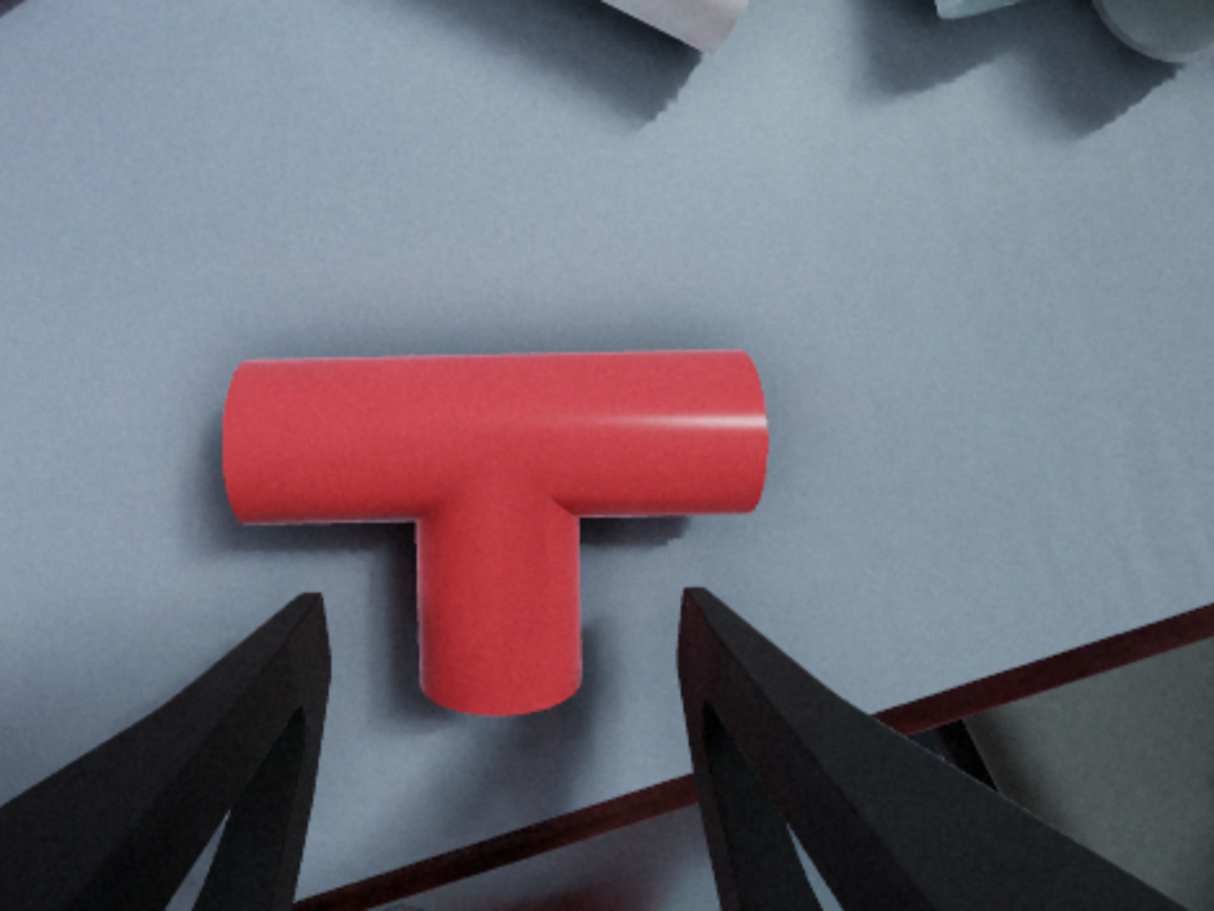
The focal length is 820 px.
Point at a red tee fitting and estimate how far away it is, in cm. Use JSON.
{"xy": [490, 526], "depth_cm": 10.9}
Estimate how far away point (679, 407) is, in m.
0.109
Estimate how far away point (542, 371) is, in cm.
11.3
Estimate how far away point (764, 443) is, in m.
0.108
